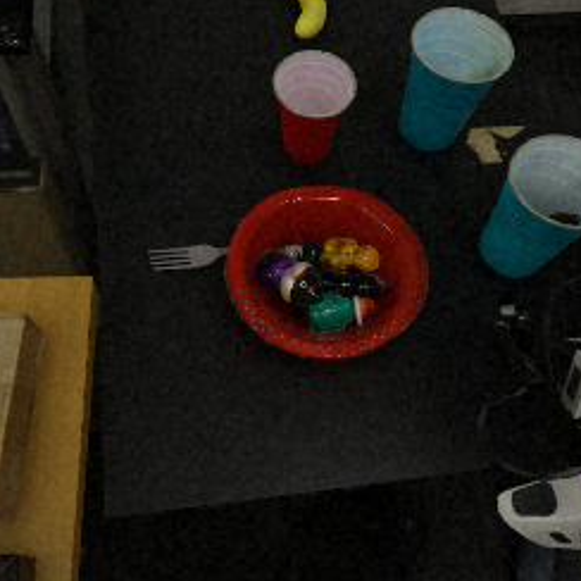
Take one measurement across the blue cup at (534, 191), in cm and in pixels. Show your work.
Actual span: about 8.8 cm
Edges: (512, 158), (569, 242)
Span in pixels = sqrt((569 - 512)^2 + (242 - 158)^2) = 102 px
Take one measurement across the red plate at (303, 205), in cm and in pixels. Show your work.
Actual span: about 18.1 cm
Edges: (226, 272), (428, 272)
Span in pixels = 428 - 226 = 202 px
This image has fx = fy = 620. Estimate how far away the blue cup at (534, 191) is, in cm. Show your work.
Distance from the camera = focal length * actual span / span in pixels = 620 * 8.8 / 102 = 53.5 cm
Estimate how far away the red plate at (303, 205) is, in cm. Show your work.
Distance from the camera = focal length * actual span / span in pixels = 620 * 18.1 / 202 = 55.6 cm
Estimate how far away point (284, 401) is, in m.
0.547
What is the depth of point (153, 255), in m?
0.600
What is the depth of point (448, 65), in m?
0.646
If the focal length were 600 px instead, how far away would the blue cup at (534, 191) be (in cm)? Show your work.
Distance from the camera = focal length * actual span / span in pixels = 600 * 8.8 / 102 = 51.8 cm
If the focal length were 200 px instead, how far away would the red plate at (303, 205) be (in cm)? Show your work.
Distance from the camera = focal length * actual span / span in pixels = 200 * 18.1 / 202 = 17.9 cm
